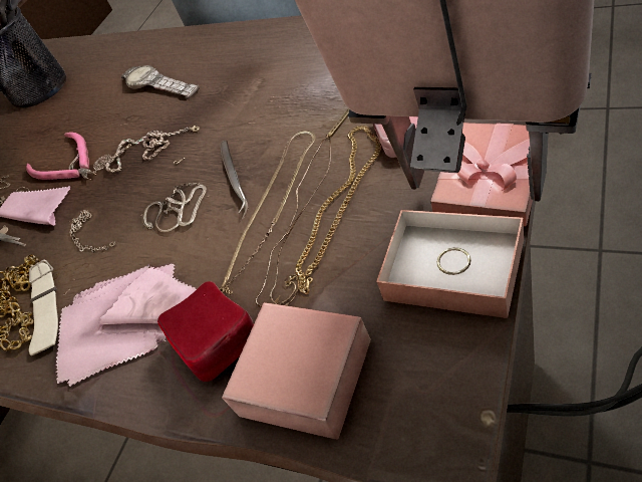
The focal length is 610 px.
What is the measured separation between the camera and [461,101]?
335 mm

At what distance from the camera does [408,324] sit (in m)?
0.42

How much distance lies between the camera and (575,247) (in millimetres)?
1287

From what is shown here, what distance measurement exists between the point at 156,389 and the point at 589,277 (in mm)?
1033

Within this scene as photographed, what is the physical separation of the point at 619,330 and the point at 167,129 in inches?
36.43

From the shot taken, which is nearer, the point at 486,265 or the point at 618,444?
the point at 486,265

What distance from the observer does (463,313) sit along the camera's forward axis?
1.352ft

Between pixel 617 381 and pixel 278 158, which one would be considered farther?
pixel 617 381

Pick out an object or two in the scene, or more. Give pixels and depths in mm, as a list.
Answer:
- pink-handled pliers [39, 175]: 655 mm
- small pink polishing cloth [41, 204]: 625 mm
- silver flat chain [166, 211]: 563 mm
- pink cloths [105, 348]: 478 mm
- black mesh cup [47, 83]: 766 mm
- red velvet box [224, 332]: 420 mm

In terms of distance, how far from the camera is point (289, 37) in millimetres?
706

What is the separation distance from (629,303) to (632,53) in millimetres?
794

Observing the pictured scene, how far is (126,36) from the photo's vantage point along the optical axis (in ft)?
2.71

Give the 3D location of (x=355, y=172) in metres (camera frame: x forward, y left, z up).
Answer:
(0.530, -0.030, 0.060)

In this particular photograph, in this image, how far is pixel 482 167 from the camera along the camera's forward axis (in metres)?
0.46

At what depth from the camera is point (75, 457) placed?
1.30 metres

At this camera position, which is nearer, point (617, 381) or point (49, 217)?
point (49, 217)

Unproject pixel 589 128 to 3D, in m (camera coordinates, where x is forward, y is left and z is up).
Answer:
(1.490, -0.659, 0.277)

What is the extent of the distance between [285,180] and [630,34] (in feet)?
4.95
